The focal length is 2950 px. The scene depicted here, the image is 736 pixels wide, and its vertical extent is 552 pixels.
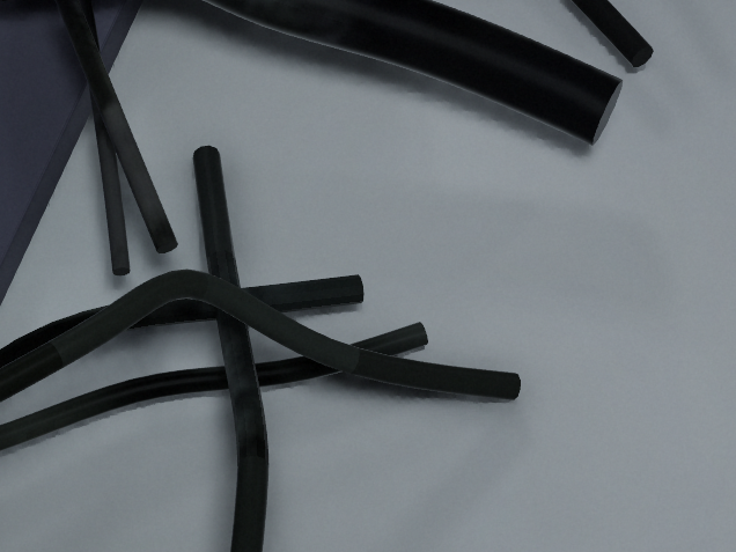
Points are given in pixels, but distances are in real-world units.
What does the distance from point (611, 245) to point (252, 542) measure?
147 millimetres

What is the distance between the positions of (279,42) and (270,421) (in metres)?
0.120

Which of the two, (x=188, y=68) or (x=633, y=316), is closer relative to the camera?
(x=633, y=316)

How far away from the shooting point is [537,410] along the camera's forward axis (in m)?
0.722

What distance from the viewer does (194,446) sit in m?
0.718

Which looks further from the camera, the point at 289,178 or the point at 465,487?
the point at 289,178

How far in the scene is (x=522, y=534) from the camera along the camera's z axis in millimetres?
702

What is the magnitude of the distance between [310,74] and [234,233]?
5.5 centimetres

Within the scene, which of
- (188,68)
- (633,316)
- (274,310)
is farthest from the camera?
(188,68)

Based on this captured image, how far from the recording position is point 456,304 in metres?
0.740

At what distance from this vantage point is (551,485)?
0.709 m

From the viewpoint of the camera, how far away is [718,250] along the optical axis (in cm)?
74.8

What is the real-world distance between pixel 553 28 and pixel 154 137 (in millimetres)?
111

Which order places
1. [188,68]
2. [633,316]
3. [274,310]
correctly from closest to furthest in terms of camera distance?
[274,310] < [633,316] < [188,68]

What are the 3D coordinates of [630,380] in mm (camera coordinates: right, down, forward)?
(64, 26, 726)

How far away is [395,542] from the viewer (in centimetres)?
70.1

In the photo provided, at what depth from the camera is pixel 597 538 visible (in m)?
0.700

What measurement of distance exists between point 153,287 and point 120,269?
59 mm

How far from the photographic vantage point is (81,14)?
742mm

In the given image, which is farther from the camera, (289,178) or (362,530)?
(289,178)

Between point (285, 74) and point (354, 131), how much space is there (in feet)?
0.088

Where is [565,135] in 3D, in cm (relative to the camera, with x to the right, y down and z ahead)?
(5.1, -3.7, 77.0)

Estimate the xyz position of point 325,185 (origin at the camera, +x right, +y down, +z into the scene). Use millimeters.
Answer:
(-11, -23, 763)
